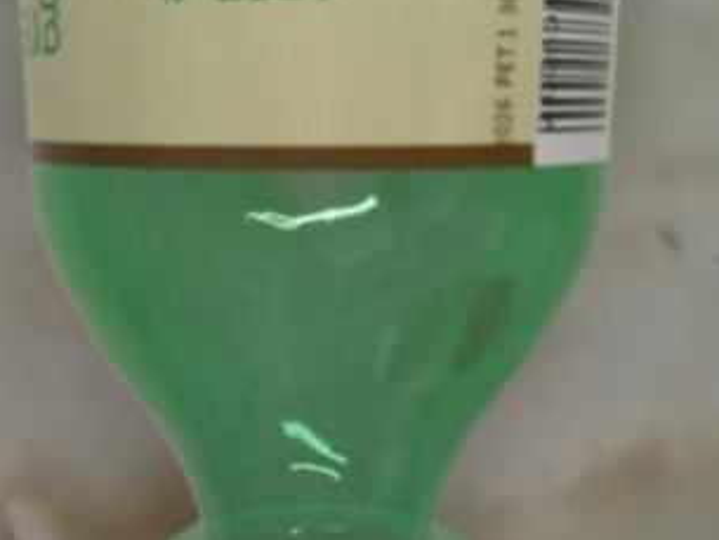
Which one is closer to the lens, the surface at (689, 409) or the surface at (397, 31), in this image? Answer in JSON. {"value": "surface at (397, 31)"}
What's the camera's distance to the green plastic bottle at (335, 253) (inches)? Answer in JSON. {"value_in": 5.0}
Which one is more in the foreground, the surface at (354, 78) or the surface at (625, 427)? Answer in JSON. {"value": "surface at (354, 78)"}
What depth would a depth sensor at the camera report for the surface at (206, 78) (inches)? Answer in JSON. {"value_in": 4.9}
